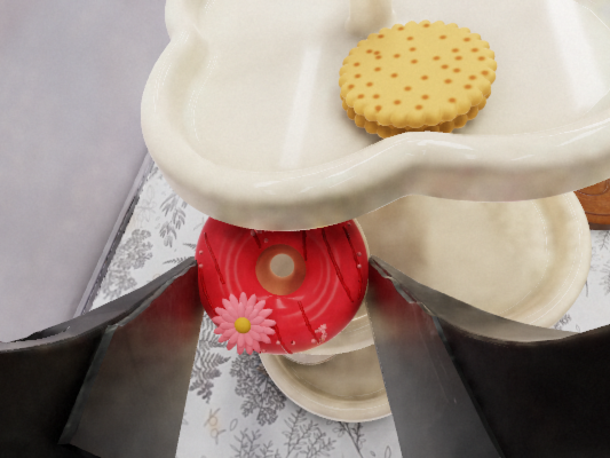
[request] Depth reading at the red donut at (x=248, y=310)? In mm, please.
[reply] 123 mm
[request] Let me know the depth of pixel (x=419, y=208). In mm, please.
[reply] 234 mm
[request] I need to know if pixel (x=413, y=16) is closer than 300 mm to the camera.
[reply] yep
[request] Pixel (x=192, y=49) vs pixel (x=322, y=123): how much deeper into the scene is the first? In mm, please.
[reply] 21 mm
